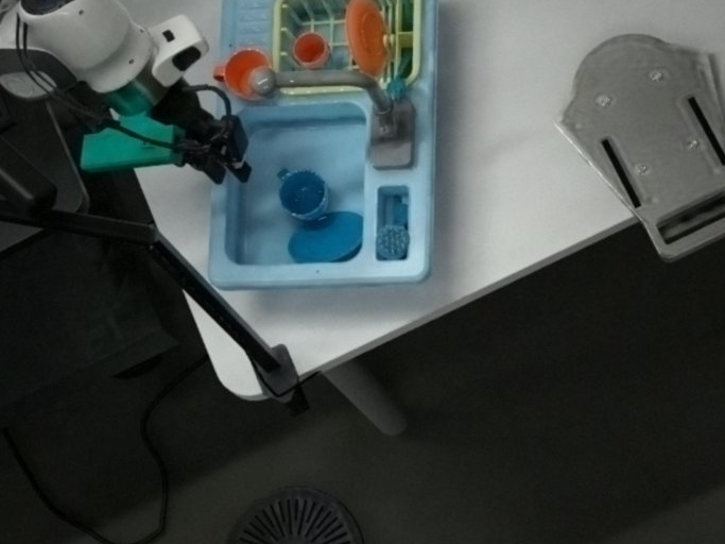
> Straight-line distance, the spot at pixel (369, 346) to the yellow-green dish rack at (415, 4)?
About 0.41 meters.
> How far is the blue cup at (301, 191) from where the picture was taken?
Roughly 2.46 meters.
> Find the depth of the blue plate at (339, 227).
Its depth is about 2.43 meters.
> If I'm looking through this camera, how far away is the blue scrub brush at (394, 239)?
2.36 meters.
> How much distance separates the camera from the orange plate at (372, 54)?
Looks like 2.42 meters.
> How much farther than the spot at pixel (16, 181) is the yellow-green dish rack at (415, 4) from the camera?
0.50 meters, approximately.
